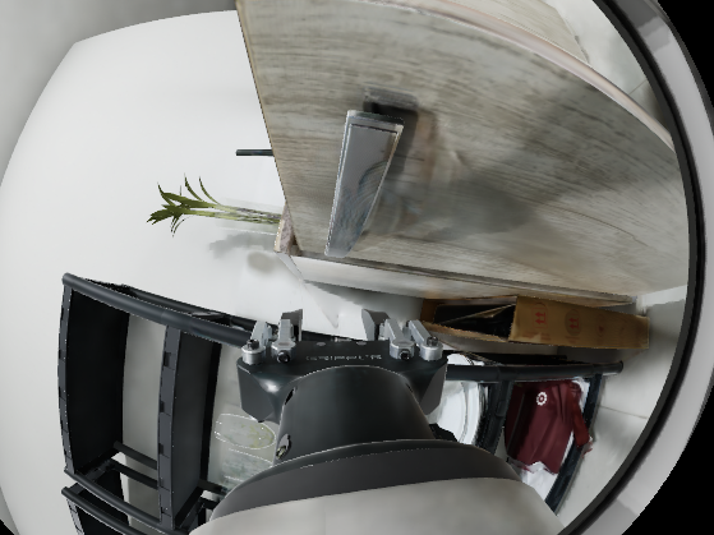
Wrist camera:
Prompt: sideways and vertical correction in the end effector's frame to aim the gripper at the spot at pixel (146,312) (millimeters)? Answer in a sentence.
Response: The in-plane displacement from the gripper axis to the spot at pixel (146,312) amounts to 347 mm left and 93 mm down.

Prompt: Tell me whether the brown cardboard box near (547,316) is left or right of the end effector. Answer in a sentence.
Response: Aligning the TCP with the brown cardboard box near (547,316) requires a shift to the right.

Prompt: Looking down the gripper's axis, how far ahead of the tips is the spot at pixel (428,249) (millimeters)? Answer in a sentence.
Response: Moving straight along its axis, the tool tip reaches the level of the spot at pixel (428,249) after 62 mm.

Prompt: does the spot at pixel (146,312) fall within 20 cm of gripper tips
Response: no

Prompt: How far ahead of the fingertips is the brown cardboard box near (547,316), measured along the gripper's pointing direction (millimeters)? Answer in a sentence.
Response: The forward offset of the brown cardboard box near (547,316) from the gripper's fingertips along the gripper's axis is 147 mm.

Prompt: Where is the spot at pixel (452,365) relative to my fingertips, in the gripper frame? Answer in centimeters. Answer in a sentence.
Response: The TCP reaches the spot at pixel (452,365) after a tool-frame translation of 23.9 cm right, 18.4 cm down and 22.1 cm forward.

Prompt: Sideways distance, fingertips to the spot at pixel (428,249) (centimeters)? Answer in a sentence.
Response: The off-center distance of the spot at pixel (428,249) from the gripper centerline is 10.5 cm right.

